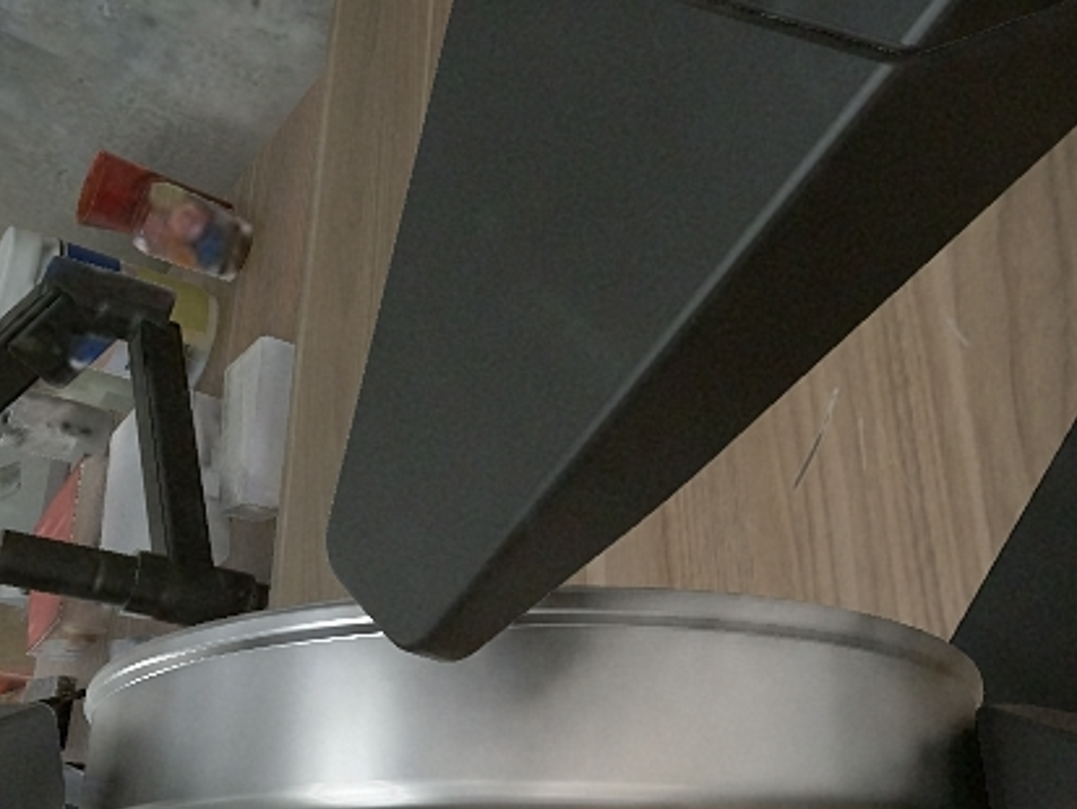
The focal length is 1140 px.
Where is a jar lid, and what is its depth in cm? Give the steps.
Position in the image: (199, 724)
Edges: (86, 751), (977, 731)
Apparent span = √((977 − 86)² + (751 − 731)²) = 891 px
Physical span ≈ 6.9 cm
Depth = focal length × physical span ÷ apparent span = 1140 × 6.9 ÷ 891 = 8.8 cm
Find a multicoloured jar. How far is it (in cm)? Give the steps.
Position in the image: (160, 225)
Edges: (136, 211), (249, 249)
Apparent span = √((249 − 136)² + (249 − 211)²) = 119 px
Physical span ≈ 10.9 cm
Depth = focal length × physical span ÷ apparent span = 1140 × 10.9 ÷ 119 = 104.4 cm
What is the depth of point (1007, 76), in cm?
4.2
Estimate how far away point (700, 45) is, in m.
0.05
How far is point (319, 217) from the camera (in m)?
0.87
